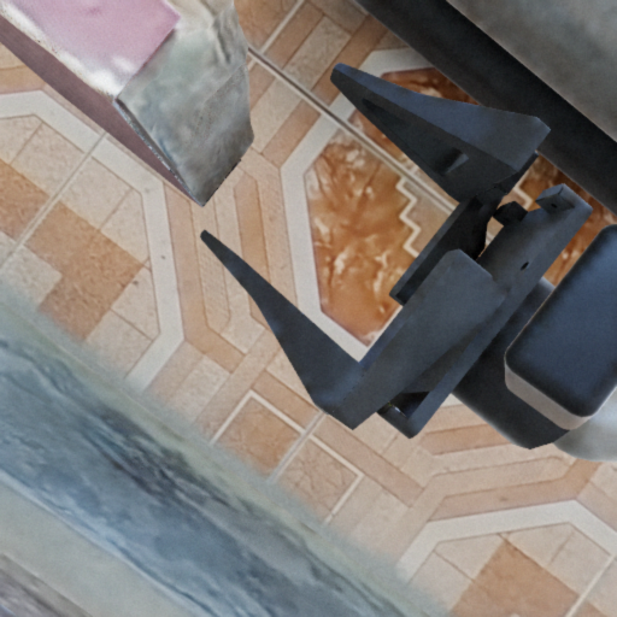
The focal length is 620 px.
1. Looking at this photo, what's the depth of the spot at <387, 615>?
49.2 cm.
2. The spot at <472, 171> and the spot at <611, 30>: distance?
22.0 cm.
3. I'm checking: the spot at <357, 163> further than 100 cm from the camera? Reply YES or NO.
NO.
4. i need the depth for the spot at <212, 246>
22.4 cm.
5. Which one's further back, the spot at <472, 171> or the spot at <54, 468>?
The spot at <54, 468>.
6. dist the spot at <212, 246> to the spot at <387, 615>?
39.0 cm.
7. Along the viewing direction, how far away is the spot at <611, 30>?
37.2 cm.
